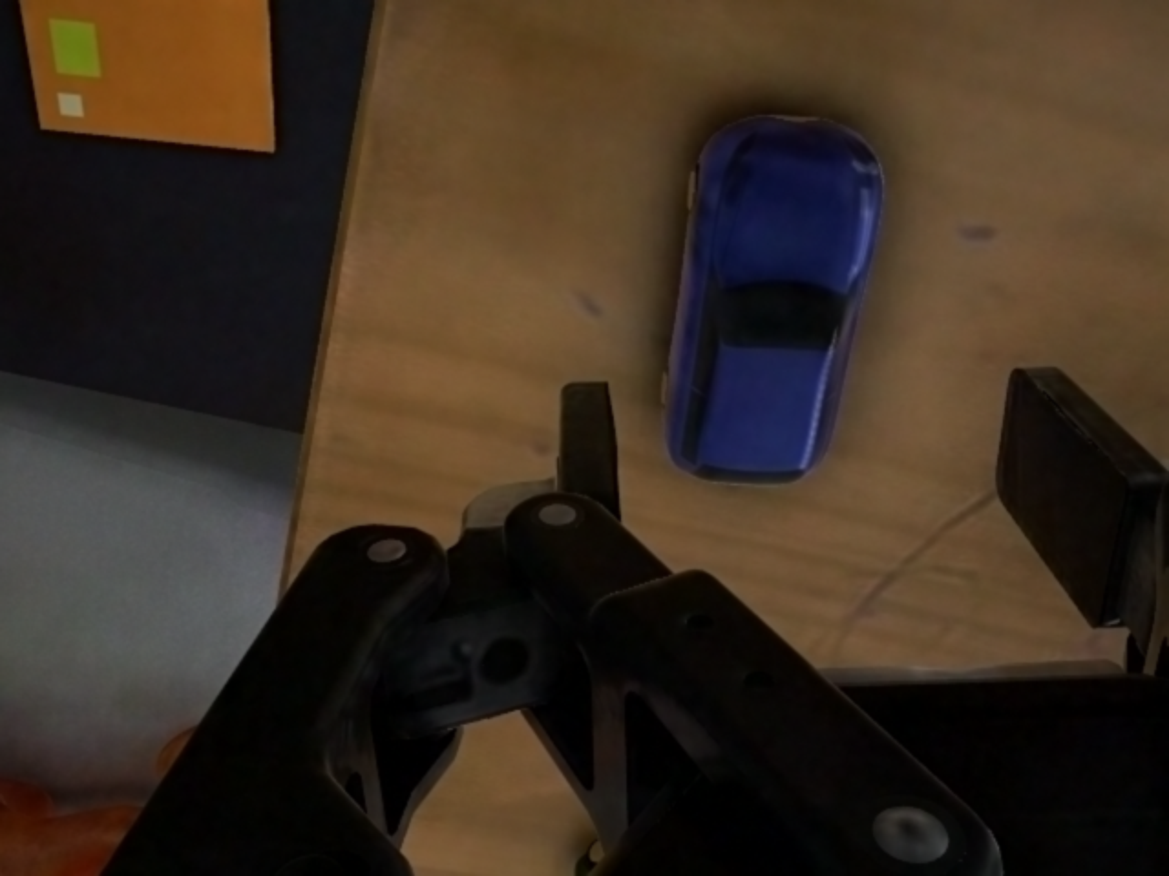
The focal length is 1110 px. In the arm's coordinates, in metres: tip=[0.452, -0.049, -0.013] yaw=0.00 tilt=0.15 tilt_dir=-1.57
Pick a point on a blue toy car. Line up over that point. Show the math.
Blue toy car: at (720, 376)
Where the gripper would land: (774, 346)
Offset right in the image: about -0.009 m
Offset up in the image: about -0.007 m
Image right, in the arm's axes = (cos(yaw), sin(yaw)) = (cos(0.00), sin(0.00)) = (1.000, 0.000)
Image up, in the arm's axes = (-sin(yaw), cos(yaw)) = (0.000, 1.000)
Move = offset right * image right + offset up * image up = -0.009 * (1.000, 0.000) + (-0.007) * (0.000, 1.000) = (-0.009, -0.007) m
Goal = tip + move = (0.452, -0.049) + (-0.009, -0.007) = (0.443, -0.056) m
Distance to move = sqrt((-0.009)^2 + (-0.007)^2) = 0.011 m
Lined up already (within 0.02 m)? 0.011 < 0.02, so yes
